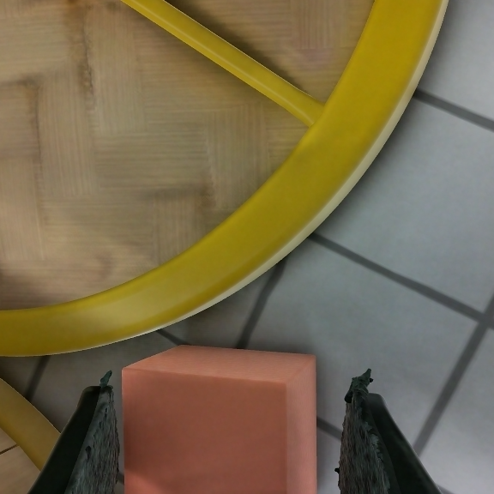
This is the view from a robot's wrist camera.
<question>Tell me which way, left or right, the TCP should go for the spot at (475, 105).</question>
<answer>Right.</answer>
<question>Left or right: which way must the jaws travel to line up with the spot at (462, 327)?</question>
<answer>Right.</answer>
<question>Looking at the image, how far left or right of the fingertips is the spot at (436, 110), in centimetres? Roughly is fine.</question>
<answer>Right by 5 centimetres.</answer>
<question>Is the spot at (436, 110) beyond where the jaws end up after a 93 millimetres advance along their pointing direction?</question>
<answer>No.</answer>
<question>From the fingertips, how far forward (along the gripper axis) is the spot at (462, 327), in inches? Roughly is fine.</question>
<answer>~1 inch.</answer>
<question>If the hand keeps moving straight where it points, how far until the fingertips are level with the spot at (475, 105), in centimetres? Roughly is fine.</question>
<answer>~5 centimetres.</answer>
